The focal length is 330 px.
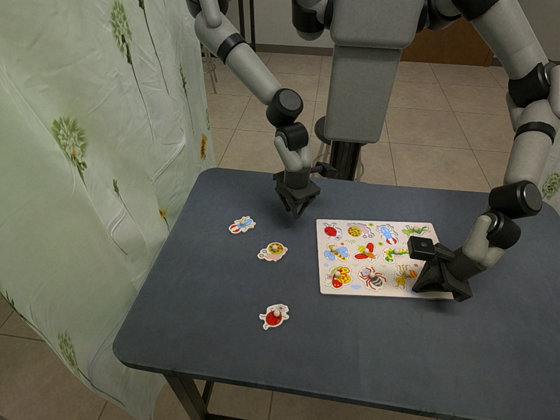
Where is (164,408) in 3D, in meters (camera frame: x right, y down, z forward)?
(-0.420, 0.723, 1.205)

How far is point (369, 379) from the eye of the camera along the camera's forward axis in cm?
58.0

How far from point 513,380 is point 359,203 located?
49.6 centimetres

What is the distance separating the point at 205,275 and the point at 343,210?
397 millimetres

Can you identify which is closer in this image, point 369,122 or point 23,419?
point 369,122

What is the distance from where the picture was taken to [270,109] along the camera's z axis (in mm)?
667

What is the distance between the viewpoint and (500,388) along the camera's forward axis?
0.572 metres

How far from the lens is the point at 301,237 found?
81.8 cm

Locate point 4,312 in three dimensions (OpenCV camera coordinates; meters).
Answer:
(-1.227, 0.457, 1.472)

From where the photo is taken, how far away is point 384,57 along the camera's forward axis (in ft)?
2.706

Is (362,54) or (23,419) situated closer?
(362,54)

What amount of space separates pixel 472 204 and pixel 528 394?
0.489m

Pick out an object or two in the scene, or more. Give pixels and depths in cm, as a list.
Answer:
- insect knob puzzle board [345,235]: 81.4 cm

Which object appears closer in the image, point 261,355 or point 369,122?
point 261,355

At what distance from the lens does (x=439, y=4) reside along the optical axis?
28.26 inches

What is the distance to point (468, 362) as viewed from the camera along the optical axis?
602 millimetres

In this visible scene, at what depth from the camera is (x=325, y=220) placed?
0.853m

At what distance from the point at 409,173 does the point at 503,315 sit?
168.8 cm
